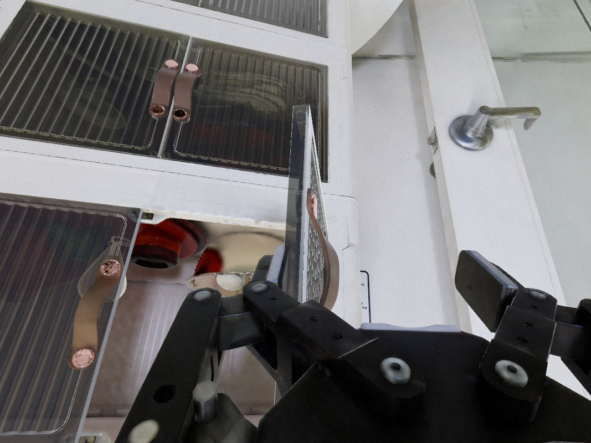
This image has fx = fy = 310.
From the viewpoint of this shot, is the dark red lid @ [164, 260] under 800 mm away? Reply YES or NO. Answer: YES.
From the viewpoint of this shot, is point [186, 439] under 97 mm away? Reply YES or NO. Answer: YES.
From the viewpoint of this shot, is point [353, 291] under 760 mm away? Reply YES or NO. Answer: YES.
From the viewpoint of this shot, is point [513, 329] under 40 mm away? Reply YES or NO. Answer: NO.
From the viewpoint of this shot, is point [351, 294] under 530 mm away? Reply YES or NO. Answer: YES.
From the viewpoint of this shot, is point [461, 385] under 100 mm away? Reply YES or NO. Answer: YES.
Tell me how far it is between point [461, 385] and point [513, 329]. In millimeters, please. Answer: Approx. 25 mm.
